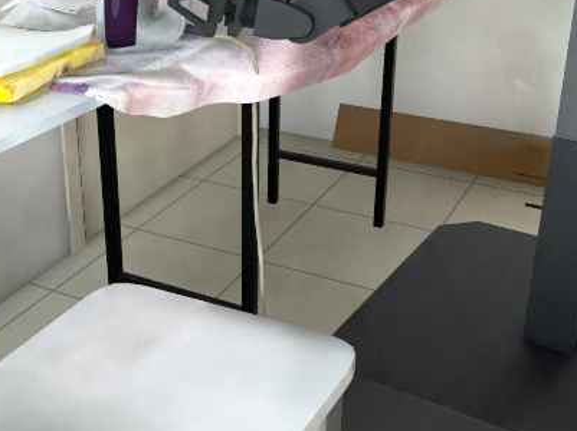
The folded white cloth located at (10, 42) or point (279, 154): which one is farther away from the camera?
Point (279, 154)
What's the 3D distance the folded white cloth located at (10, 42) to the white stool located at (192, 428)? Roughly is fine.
53 cm
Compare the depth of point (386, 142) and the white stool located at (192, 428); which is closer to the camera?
The white stool located at (192, 428)
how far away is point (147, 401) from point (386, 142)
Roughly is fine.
130 cm
